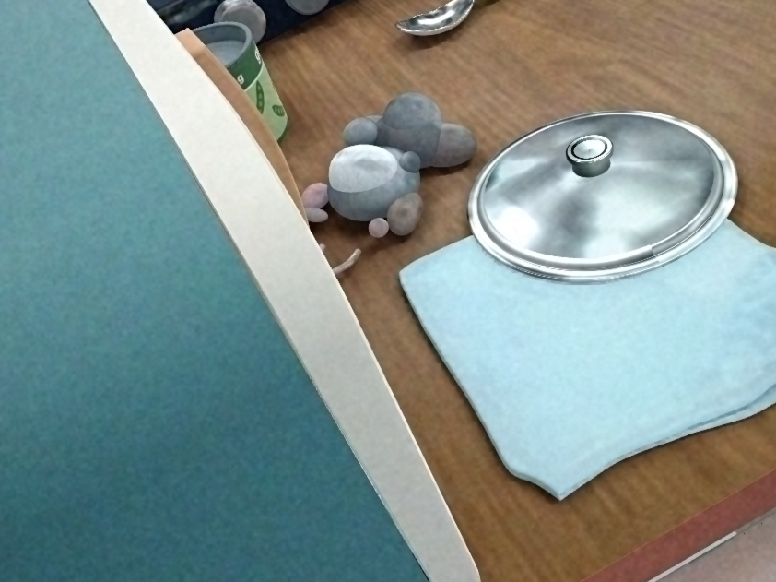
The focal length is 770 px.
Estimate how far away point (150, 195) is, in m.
0.112
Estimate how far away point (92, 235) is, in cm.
11.1
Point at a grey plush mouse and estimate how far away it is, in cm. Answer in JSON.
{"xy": [357, 192], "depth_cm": 31.5}
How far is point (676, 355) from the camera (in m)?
0.235
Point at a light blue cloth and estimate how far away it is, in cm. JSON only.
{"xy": [503, 334], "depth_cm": 26.2}
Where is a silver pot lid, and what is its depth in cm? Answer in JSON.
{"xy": [629, 171], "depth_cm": 28.2}
